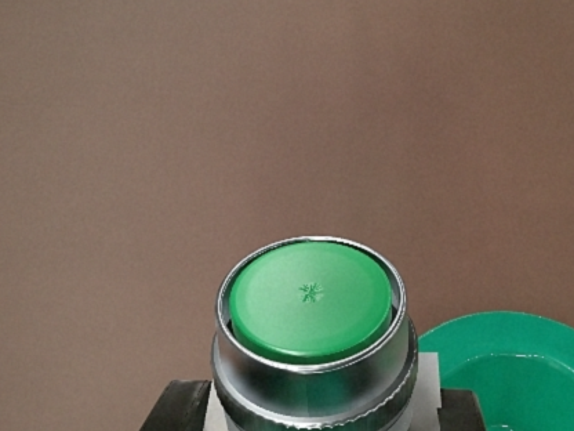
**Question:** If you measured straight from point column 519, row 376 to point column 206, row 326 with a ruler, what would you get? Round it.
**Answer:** 0.10 m

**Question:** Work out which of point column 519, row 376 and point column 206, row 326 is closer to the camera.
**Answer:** point column 519, row 376

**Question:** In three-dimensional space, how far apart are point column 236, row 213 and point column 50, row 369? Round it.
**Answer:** 0.08 m

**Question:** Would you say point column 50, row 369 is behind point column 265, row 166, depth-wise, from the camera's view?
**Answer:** no

